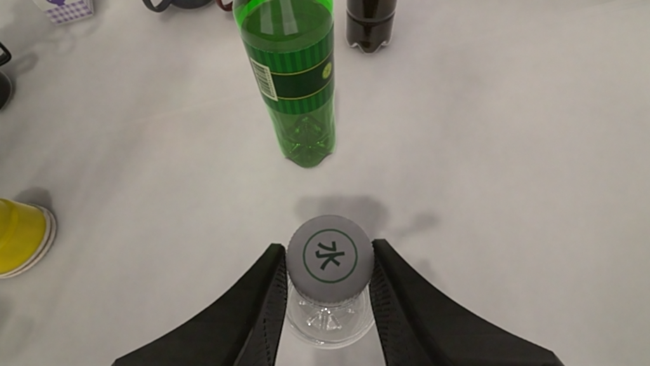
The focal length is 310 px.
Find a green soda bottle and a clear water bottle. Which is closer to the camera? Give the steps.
Green soda bottle: pixel (286, 37), depth: about 17.2 cm
Clear water bottle: pixel (334, 266), depth: about 10.3 cm
Compare the depths: 10.3 < 17.2
Answer: clear water bottle
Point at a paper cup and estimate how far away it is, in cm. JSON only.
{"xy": [37, 259], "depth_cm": 29.1}
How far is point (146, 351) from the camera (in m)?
0.056
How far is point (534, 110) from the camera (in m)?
0.343
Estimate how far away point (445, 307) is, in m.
0.072
